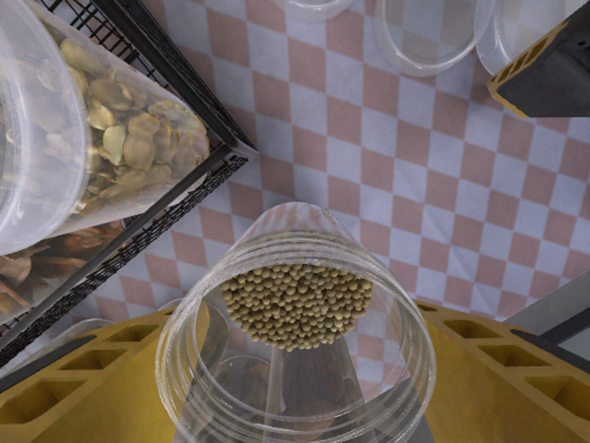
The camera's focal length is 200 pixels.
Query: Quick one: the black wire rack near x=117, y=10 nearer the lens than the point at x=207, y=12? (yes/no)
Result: Yes
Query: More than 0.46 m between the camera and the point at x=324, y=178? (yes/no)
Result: No
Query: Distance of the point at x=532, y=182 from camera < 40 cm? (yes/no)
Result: Yes
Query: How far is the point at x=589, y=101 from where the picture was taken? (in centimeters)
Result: 12.0
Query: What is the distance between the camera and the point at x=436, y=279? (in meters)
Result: 0.214
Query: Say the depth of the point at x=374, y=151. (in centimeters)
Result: 18.3
